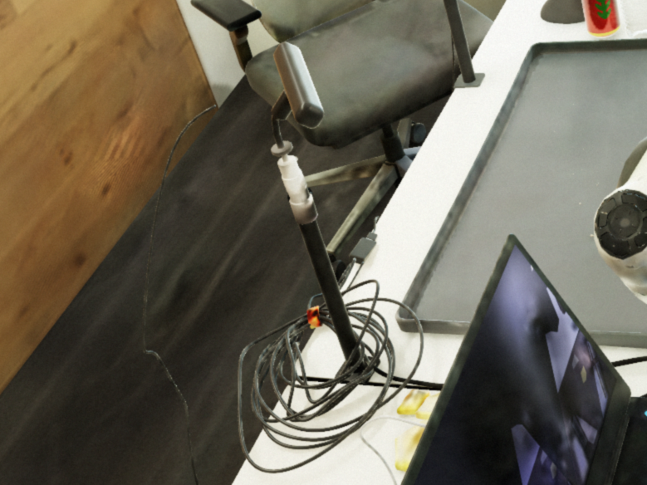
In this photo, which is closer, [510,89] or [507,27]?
[510,89]

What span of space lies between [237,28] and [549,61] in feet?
2.674

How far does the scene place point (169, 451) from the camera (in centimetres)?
286.8

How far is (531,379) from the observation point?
1.371 meters

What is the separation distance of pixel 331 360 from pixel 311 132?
3.717 feet

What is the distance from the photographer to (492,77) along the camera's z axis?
232.7 centimetres

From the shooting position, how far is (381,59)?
2958mm

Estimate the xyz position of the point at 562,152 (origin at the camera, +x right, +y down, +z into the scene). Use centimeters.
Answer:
(41.0, -15.4, 205.2)

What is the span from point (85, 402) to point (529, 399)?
1954 millimetres

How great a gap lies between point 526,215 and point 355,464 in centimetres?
55.7

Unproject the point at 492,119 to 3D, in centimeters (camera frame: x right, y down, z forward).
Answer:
(31.1, -22.7, 220.8)

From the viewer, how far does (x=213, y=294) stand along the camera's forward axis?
332.0 centimetres

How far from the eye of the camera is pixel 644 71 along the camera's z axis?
2.182 m

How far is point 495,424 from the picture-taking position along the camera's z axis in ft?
4.254

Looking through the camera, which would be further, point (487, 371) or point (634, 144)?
point (634, 144)

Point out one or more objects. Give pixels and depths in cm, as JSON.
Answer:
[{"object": "water bottle", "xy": [637, 24], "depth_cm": 224.7}]

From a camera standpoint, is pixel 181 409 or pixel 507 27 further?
pixel 181 409

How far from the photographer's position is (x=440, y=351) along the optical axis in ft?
5.729
